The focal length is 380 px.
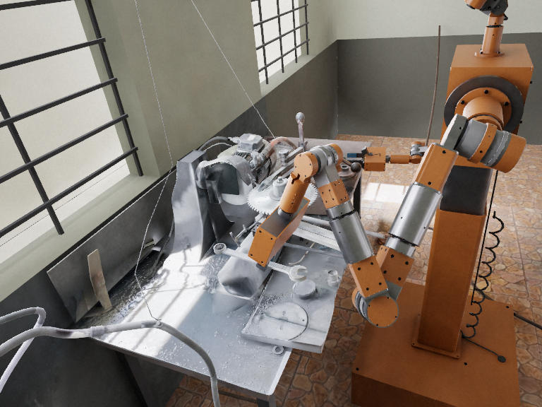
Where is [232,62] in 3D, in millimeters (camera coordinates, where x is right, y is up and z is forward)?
(-190, 695, 1895)

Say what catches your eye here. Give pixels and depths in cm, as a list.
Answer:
- silver combination wrench (293,273): 85.5 cm
- large grey disc (295,317): 108.9 cm
- small grey disc (309,286): 114.8 cm
- hose (115,327): 75.0 cm

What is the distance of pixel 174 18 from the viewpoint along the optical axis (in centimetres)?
145.3

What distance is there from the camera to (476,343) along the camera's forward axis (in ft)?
4.95

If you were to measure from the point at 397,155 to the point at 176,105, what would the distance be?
0.96 meters

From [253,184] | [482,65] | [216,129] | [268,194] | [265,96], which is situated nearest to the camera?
[482,65]

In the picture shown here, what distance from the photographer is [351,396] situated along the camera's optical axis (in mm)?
1546

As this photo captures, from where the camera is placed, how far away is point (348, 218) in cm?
70.3

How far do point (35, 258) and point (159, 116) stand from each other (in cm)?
64.4

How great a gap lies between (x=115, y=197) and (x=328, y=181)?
37.26 inches

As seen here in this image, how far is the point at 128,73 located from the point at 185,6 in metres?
0.42

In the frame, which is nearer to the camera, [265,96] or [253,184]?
[253,184]

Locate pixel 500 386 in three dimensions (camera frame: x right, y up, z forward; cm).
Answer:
(81.4, -64.6, 136.1)

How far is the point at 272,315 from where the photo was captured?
111.0cm

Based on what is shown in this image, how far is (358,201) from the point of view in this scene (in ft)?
7.50

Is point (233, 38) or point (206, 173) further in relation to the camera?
point (233, 38)

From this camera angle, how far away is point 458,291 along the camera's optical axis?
1.32m

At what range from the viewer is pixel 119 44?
4.077 ft
